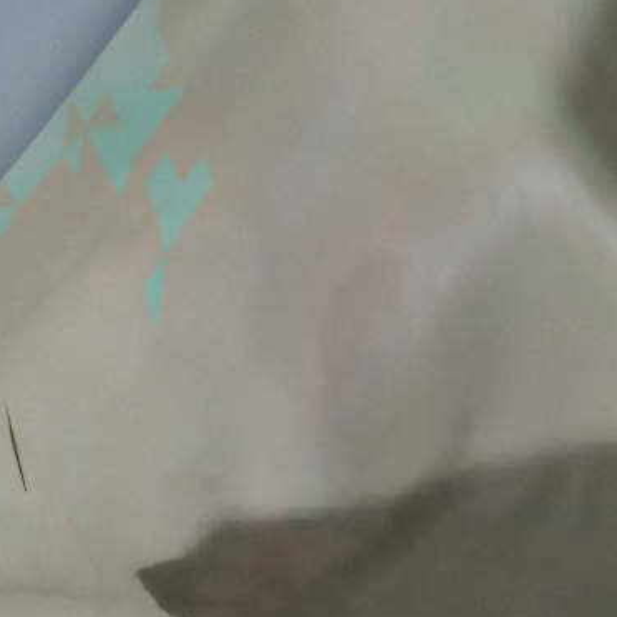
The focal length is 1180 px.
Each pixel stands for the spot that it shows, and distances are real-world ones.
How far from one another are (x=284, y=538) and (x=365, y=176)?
0.048 metres

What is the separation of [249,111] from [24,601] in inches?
3.31

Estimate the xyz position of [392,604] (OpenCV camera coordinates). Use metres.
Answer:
(0.012, 0.045, 0.182)

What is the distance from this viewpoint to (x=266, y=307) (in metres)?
0.145

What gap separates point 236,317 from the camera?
143mm

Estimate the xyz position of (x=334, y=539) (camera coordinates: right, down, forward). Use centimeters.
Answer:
(0.3, 3.0, 15.7)

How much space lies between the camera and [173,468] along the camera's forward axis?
0.145m

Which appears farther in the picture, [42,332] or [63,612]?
[63,612]

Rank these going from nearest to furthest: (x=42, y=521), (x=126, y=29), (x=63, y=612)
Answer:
(x=126, y=29) < (x=42, y=521) < (x=63, y=612)

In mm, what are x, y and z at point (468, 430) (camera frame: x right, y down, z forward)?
(22, 17, 165)

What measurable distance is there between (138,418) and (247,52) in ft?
0.154

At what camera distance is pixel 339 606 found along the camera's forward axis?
0.179 meters

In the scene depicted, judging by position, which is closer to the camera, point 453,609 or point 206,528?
point 206,528

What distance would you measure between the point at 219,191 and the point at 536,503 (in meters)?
0.070

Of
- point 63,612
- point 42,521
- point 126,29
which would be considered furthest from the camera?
point 63,612

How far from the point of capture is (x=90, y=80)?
13.3 cm

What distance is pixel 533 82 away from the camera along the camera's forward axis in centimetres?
15.6

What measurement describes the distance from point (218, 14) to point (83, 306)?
39mm

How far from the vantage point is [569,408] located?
175 millimetres

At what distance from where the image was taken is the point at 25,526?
157mm

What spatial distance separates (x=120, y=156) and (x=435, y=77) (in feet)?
0.142

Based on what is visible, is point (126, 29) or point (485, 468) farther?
point (485, 468)

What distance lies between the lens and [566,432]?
176 millimetres
